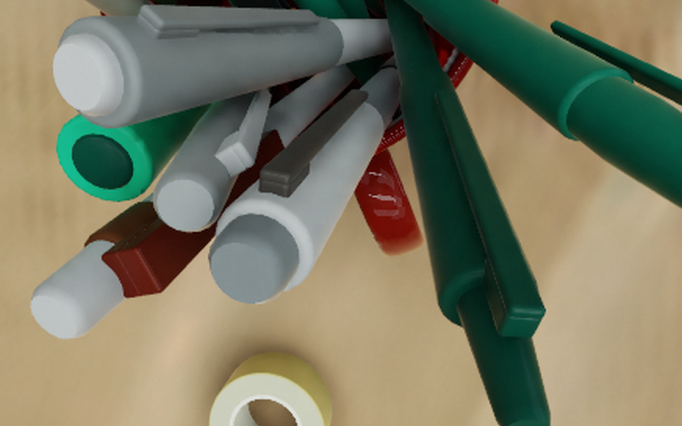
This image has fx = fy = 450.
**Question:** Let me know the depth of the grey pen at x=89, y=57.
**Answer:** Roughly 3.9 centimeters

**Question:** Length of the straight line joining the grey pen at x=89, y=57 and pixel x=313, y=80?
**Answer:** Roughly 8.4 centimeters

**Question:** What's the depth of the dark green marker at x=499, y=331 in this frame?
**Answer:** Roughly 3.9 centimeters

